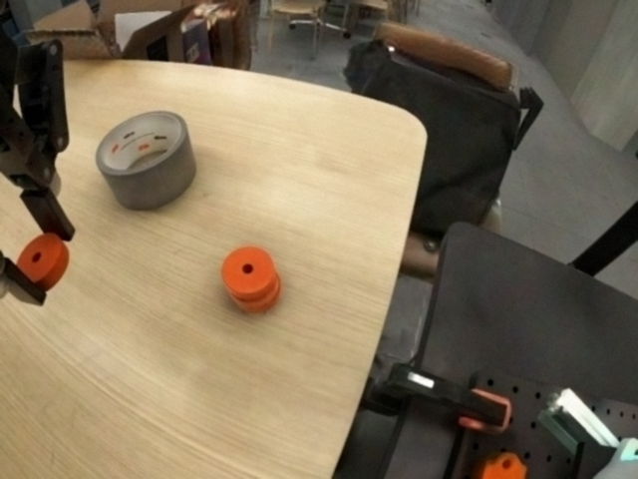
The orange circle at (259, 301) appears at a camera distance of 0.208 meters.
The straight-line distance between the orange circle at (259, 301) and the spot at (303, 197) is 0.116 meters.
Comparing how far the spot at (32, 403) and the spot at (239, 164) are from the camera, the nearer is the spot at (32, 403).
The distance between the lens and the spot at (244, 445) is 0.171 meters.
The spot at (25, 355) lies at roughly 0.175 meters from the camera.
